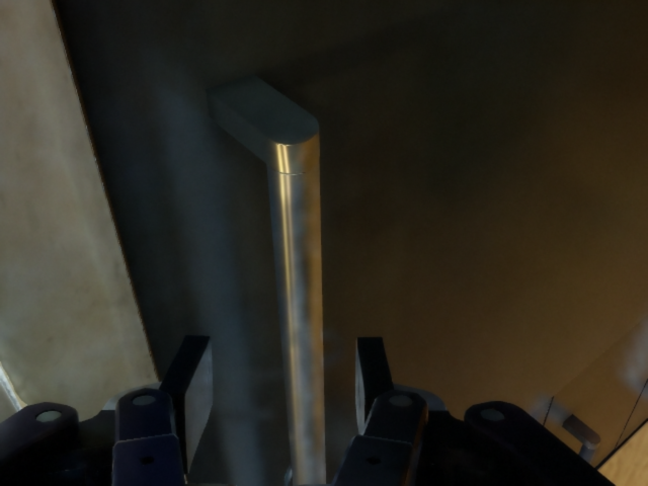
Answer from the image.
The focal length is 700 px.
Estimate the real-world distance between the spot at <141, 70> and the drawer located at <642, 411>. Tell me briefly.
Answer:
Around 857 mm, point to point.
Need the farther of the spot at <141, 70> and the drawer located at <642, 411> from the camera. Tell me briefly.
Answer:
My answer is the drawer located at <642, 411>.
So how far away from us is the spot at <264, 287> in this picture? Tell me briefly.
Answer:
It's roughly 235 mm from the lens.
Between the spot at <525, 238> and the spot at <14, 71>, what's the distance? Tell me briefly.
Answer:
My estimate is 278 mm.
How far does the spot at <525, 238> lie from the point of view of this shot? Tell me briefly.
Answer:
Roughly 356 mm from the viewpoint.
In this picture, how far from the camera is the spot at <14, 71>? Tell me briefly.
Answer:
132 mm, roughly.
